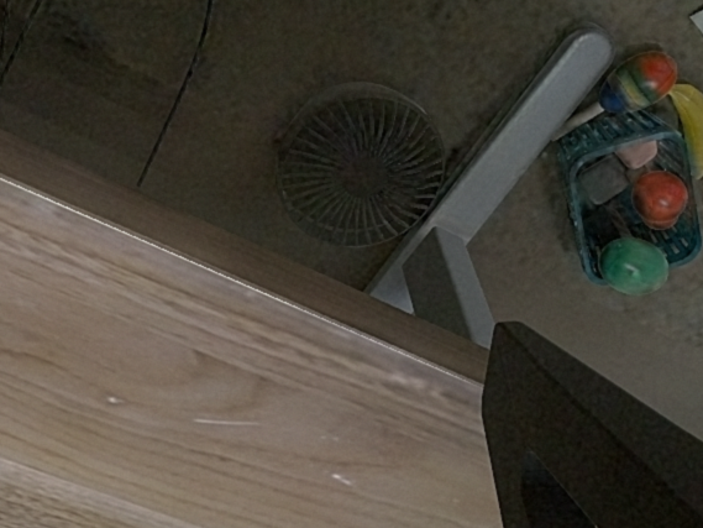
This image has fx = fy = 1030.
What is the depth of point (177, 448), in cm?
36.7
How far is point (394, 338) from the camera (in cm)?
34.8
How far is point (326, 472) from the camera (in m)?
0.38
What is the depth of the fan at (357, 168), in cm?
129.2
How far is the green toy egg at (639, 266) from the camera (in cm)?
122.1
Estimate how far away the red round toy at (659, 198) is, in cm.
124.8
